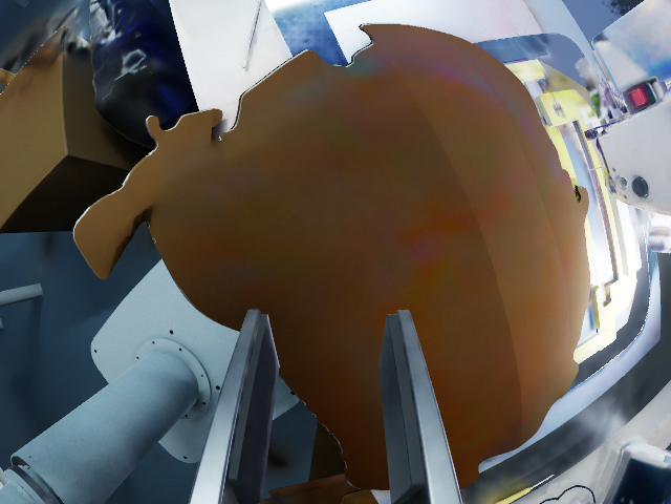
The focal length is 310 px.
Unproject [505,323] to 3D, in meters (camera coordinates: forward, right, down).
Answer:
(0.228, 0.144, 0.061)

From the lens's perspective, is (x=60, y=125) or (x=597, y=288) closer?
(x=597, y=288)

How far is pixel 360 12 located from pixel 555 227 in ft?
0.986

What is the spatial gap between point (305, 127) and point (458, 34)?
212mm

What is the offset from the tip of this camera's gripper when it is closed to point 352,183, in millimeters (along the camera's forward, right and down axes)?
(144, 16, -85)

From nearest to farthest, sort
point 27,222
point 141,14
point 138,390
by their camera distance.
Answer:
1. point 138,390
2. point 141,14
3. point 27,222

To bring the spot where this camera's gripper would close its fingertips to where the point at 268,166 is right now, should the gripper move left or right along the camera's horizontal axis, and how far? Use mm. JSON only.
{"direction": "left", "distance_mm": 57}

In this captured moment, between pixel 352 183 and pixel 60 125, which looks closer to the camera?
pixel 352 183

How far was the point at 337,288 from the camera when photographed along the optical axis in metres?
0.253

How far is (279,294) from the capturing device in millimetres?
266

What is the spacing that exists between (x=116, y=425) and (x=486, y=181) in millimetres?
662

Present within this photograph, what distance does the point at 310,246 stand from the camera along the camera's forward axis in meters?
0.248

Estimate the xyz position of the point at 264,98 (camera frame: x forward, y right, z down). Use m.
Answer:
(0.266, -0.068, -0.148)

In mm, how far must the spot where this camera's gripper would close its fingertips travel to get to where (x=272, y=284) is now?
172

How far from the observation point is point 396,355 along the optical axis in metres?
0.078

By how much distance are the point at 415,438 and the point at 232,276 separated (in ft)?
0.790

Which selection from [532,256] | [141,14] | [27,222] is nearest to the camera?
[532,256]

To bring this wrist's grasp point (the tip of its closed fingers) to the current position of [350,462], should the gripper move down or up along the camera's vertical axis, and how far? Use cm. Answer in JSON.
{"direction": "down", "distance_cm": 21.4}

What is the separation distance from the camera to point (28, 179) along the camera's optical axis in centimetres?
52.7

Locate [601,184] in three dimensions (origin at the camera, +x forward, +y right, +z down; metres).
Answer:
(0.259, 0.310, -0.079)

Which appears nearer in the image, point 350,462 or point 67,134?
point 350,462

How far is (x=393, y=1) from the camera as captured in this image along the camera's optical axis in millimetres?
263

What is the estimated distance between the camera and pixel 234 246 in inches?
10.35

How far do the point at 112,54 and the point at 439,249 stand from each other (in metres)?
0.942

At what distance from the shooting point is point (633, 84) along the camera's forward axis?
0.129m

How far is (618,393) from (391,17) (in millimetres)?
597

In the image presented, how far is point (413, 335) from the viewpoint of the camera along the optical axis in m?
0.083
